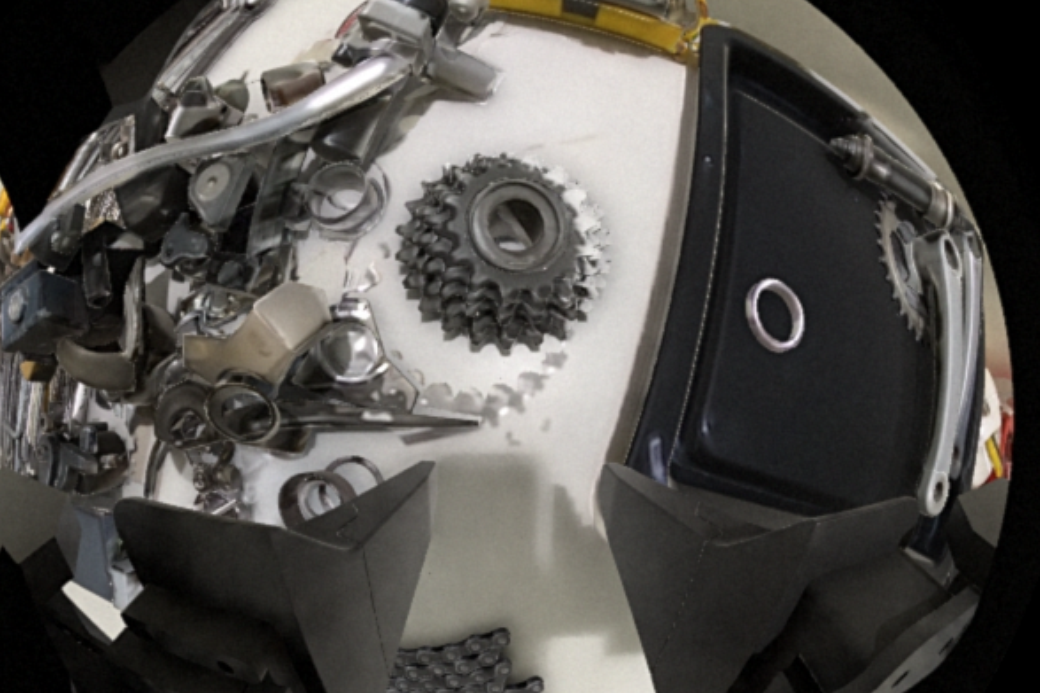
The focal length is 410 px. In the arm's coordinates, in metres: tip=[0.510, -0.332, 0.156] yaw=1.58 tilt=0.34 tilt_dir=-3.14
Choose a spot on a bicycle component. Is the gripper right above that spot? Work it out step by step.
Bicycle component: at (78, 259)
Where the gripper would land: (509, 455)
Error right in the picture ~ -0.209 m
Error up in the picture ~ 0.084 m
Picture right, in the arm's axes = (cos(yaw), sin(yaw)) = (cos(1.58), sin(1.58)) = (-0.009, 1.000)
Picture up, in the arm's axes = (-sin(yaw), cos(yaw)) = (-1.000, -0.009)
Move = error right * picture right + error up * picture up = -0.209 * (-0.009, 1.000) + 0.084 * (-1.000, -0.009) = (-0.082, -0.210) m
Goal = tip + move = (0.510, -0.332) + (-0.082, -0.210) = (0.428, -0.542) m
Length of the move = sqrt((-0.082)**2 + (-0.210)**2) = 0.225 m
Lined up (within 0.02 m)? 0.225 >= 0.02, so no
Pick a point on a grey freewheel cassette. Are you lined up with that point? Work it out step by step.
Grey freewheel cassette: at (518, 282)
Where the gripper would land: (509, 455)
Error right in the picture ~ 0.001 m
Error up in the picture ~ 0.067 m
Picture right, in the arm's axes = (cos(yaw), sin(yaw)) = (cos(1.58), sin(1.58)) = (-0.009, 1.000)
Picture up, in the arm's axes = (-sin(yaw), cos(yaw)) = (-1.000, -0.009)
Move = error right * picture right + error up * picture up = 0.001 * (-0.009, 1.000) + 0.067 * (-1.000, -0.009) = (-0.067, 0.000) m
Goal = tip + move = (0.510, -0.332) + (-0.067, 0.000) = (0.443, -0.332) m
Length of the move = sqrt((-0.067)**2 + 0.000**2) = 0.067 m
Lined up (within 0.02 m)? 0.067 >= 0.02, so no
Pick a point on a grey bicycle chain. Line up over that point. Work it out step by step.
Grey bicycle chain: at (473, 669)
Where the gripper would land: (509, 455)
Error right in the picture ~ -0.013 m
Error up in the picture ~ -0.104 m
Picture right, in the arm's axes = (cos(yaw), sin(yaw)) = (cos(1.58), sin(1.58)) = (-0.009, 1.000)
Picture up, in the arm's axes = (-sin(yaw), cos(yaw)) = (-1.000, -0.009)
Move = error right * picture right + error up * picture up = -0.013 * (-0.009, 1.000) + (-0.104) * (-1.000, -0.009) = (0.104, -0.012) m
Goal = tip + move = (0.510, -0.332) + (0.104, -0.012) = (0.614, -0.344) m
Length of the move = sqrt(0.104**2 + (-0.012)**2) = 0.105 m
Already lined up (within 0.02 m)? 0.105 >= 0.02, so no
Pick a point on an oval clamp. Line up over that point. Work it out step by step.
Oval clamp: at (181, 401)
Where the gripper would land: (509, 455)
Error right in the picture ~ -0.156 m
Error up in the picture ~ 0.018 m
Picture right, in the arm's axes = (cos(yaw), sin(yaw)) = (cos(1.58), sin(1.58)) = (-0.009, 1.000)
Picture up, in the arm's axes = (-sin(yaw), cos(yaw)) = (-1.000, -0.009)
Move = error right * picture right + error up * picture up = -0.156 * (-0.009, 1.000) + 0.018 * (-1.000, -0.009) = (-0.017, -0.156) m
Goal = tip + move = (0.510, -0.332) + (-0.017, -0.156) = (0.493, -0.488) m
Length of the move = sqrt((-0.017)**2 + (-0.156)**2) = 0.157 m
Already lined up (within 0.02 m)? 0.157 >= 0.02, so no
